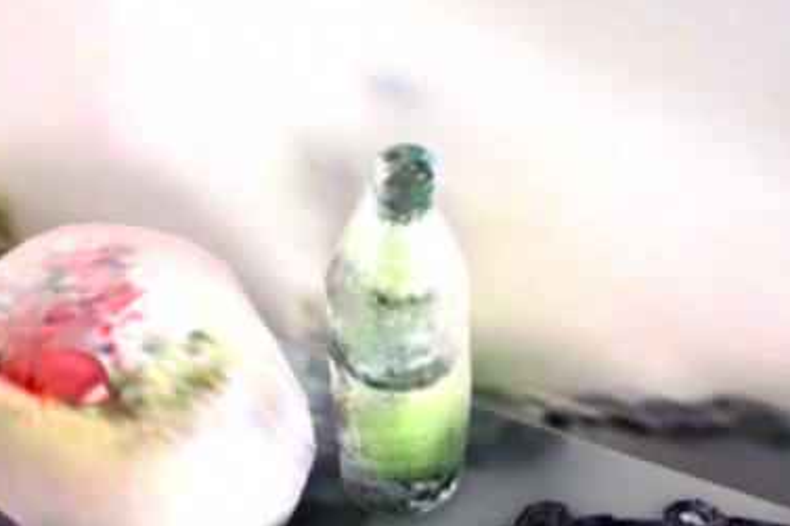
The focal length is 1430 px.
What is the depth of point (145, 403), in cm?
62.5
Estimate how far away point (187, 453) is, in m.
0.634
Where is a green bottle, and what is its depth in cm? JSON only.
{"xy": [405, 323], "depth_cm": 64.1}
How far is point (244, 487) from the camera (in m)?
0.658
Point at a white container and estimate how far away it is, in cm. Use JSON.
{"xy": [128, 397], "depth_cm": 62.1}
